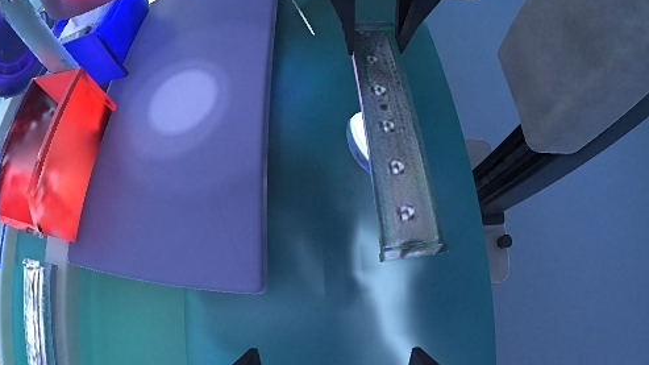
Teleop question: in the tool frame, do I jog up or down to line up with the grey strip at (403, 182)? Up.
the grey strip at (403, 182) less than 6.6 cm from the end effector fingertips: No.
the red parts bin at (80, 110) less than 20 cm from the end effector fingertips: No.
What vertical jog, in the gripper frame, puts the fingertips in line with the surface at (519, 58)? 16.6 cm up.
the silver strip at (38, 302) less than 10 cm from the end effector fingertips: No.
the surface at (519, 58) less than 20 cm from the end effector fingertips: No.
